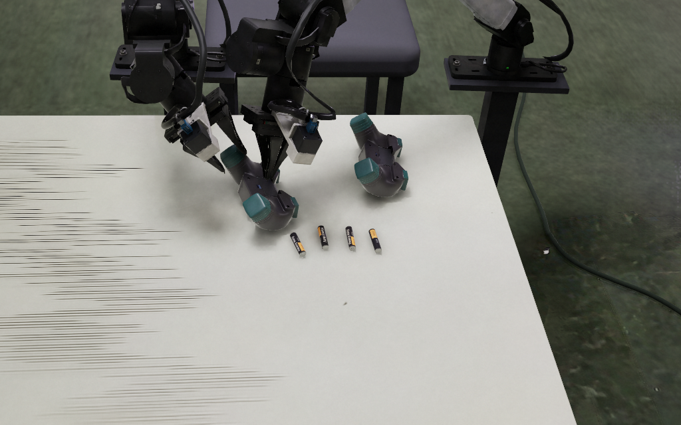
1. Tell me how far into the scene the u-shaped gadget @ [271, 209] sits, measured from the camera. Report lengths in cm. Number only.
118.4
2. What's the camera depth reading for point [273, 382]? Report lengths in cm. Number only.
102.1
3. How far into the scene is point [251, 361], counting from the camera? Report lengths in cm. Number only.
104.3
